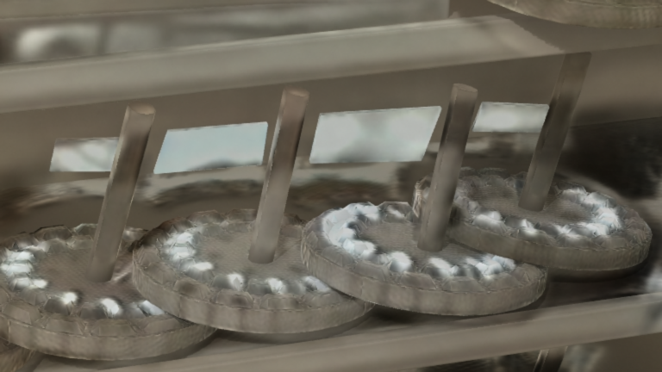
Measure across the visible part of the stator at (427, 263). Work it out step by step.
Real size ≈ 12.7 cm
Edge pixels: (304, 228), (541, 295)
Size in pixels = √((541 - 304)² + (295 - 228)²) = 246 px
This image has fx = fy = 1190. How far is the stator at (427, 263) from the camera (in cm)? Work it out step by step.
Distance from the camera = focal length × real size / size in pixels = 1190 × 12.7 / 246 = 61.4 cm
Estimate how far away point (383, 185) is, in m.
0.77
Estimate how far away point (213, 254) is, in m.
0.62
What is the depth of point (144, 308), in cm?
58.6
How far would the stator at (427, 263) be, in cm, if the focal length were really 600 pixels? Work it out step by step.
Distance from the camera = focal length × real size / size in pixels = 600 × 12.7 / 246 = 31.0 cm
